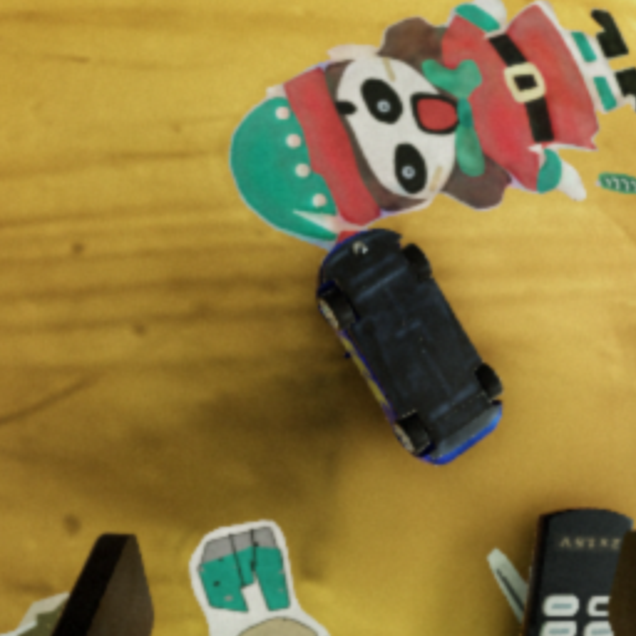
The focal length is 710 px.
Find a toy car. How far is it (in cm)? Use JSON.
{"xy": [383, 324], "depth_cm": 19.8}
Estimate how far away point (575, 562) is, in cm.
21.9
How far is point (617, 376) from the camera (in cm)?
23.9
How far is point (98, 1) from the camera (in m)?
0.20
